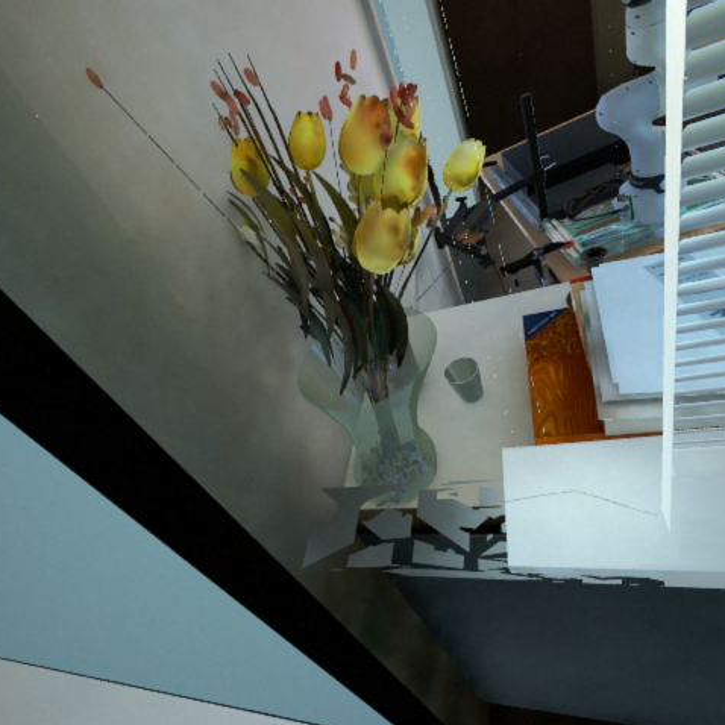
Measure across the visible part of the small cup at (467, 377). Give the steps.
True span: about 7.1 cm
Edges: (453, 361), (482, 395)
Apparent span = sqrt((482 - 453)^2 + (395 - 361)^2) = 45 px
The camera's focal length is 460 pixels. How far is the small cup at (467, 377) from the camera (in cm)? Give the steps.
Distance = focal length * true span / apparent span = 460 * 7.1 / 45 = 72.6 cm
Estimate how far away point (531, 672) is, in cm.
100.9
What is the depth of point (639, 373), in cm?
51.6
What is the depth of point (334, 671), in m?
0.845
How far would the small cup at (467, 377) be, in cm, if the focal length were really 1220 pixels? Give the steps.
Distance = focal length * true span / apparent span = 1220 * 7.1 / 45 = 192.5 cm
